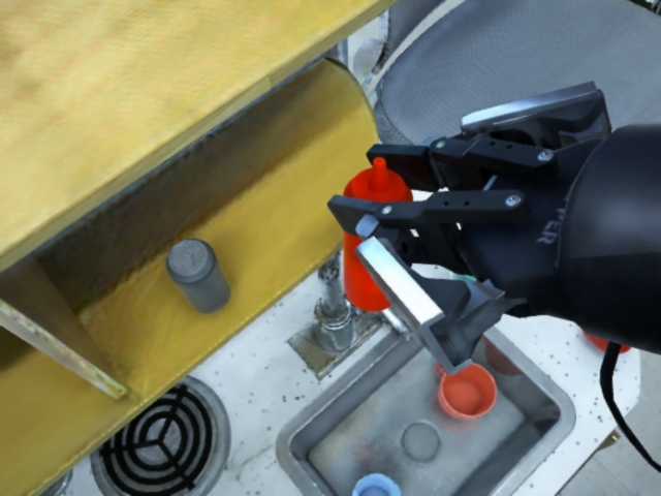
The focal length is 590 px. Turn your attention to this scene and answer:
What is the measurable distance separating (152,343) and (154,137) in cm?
18.4

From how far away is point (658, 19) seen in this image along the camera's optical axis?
0.93 meters

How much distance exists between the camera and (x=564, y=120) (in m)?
0.24

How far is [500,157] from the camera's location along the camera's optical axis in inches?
9.02

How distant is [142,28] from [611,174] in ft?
0.61

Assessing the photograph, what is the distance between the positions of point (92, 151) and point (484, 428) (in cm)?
53.7

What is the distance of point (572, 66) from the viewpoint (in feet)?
2.92

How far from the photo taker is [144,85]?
8.94 inches

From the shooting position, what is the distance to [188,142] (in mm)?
222

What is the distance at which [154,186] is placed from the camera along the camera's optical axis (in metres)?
0.42

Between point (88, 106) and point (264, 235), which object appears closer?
point (88, 106)

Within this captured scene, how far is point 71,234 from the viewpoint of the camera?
40.3cm

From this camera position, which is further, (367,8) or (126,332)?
(126,332)

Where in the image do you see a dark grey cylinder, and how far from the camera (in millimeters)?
[211, 286], 340 millimeters

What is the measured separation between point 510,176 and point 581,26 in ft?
2.71

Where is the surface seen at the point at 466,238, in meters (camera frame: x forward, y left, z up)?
(0.227, -0.052, 0.004)

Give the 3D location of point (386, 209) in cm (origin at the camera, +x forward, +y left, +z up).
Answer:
(24.8, -2.4, 1.6)

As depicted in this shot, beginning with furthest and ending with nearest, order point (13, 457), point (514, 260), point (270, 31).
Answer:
point (13, 457) → point (270, 31) → point (514, 260)
